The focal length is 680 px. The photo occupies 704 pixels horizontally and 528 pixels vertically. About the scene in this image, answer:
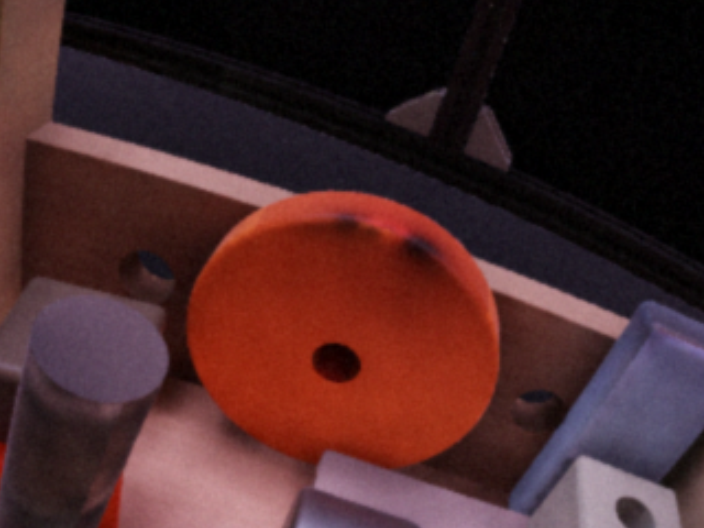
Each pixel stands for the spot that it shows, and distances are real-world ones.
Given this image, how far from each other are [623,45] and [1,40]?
12.62 inches

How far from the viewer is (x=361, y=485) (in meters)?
0.156

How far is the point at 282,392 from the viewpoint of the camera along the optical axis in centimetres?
15.7

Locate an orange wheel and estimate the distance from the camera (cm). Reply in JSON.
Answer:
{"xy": [405, 355], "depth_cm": 14.6}

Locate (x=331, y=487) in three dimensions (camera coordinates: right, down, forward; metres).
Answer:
(-0.005, 0.052, 0.152)

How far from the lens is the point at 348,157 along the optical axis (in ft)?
1.244

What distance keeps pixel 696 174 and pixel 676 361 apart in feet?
0.885

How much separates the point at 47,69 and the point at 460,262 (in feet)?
0.349

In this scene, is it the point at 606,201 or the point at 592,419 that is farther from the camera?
the point at 606,201

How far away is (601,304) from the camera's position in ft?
1.075

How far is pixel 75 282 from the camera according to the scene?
0.170m

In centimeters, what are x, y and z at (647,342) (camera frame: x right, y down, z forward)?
(6.3, 1.5, 13.5)

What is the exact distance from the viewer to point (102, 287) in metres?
0.169

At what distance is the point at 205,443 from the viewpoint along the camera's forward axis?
0.165 m

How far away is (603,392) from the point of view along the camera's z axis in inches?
5.72

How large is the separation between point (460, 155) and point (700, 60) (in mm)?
149
